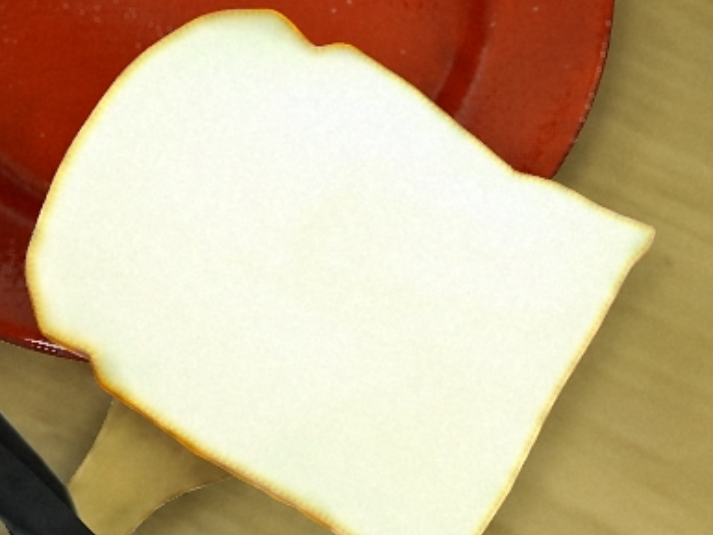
Checking the spot at (700, 402) against the white bread slice seen at (323, 191), the one with less depth is the white bread slice seen at (323, 191).
Seen from the camera, of the spot at (275, 293) and the spot at (395, 12) the further one is the spot at (395, 12).
The distance from the camera to the spot at (162, 437) is 9.8 inches.
